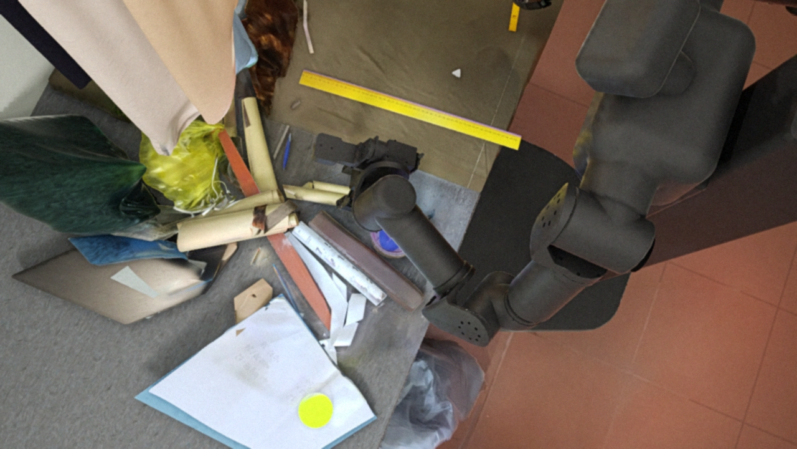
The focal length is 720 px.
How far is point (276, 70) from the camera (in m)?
1.60
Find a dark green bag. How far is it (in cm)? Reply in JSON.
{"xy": [67, 198], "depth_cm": 136.6}
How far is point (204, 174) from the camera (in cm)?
148.8
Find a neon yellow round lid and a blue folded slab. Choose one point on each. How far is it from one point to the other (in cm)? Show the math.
Neon yellow round lid: pixel (319, 405), depth ~ 144.5 cm
Blue folded slab: pixel (123, 247), depth ~ 145.1 cm
Offset in the image plane ~ 51.0 cm
Depth offset = 145.1 - 144.5 = 0.6 cm
Total distance = sqrt(offset in the image plane**2 + depth offset**2) = sqrt(51.0**2 + 0.6**2) = 51.0 cm
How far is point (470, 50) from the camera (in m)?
1.65
